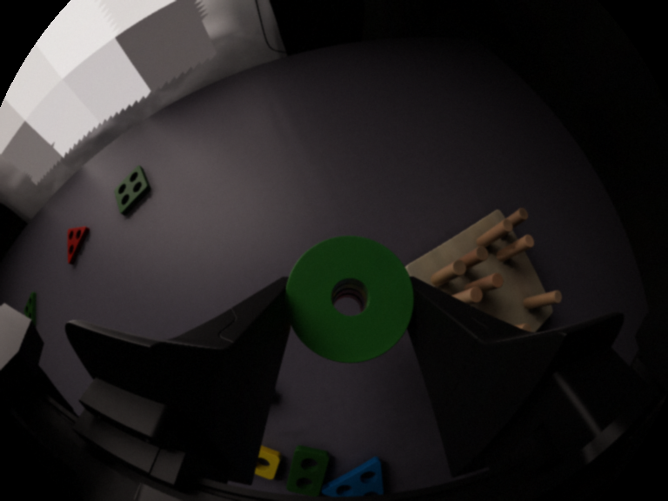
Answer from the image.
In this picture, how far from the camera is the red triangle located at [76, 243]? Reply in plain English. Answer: The distance between the camera and the red triangle located at [76, 243] comes out to 187 millimeters.
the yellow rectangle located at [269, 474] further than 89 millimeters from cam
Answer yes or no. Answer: Yes.
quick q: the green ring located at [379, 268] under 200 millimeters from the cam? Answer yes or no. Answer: Yes.
